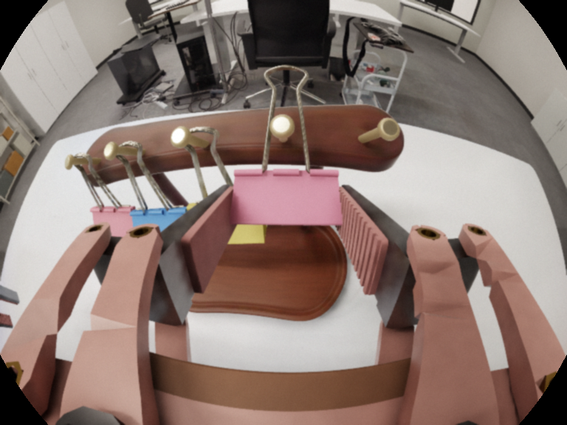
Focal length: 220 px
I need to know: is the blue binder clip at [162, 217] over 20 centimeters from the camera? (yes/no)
no
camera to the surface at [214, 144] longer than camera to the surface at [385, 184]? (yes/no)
no
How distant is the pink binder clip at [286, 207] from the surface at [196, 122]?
~8.7 centimeters
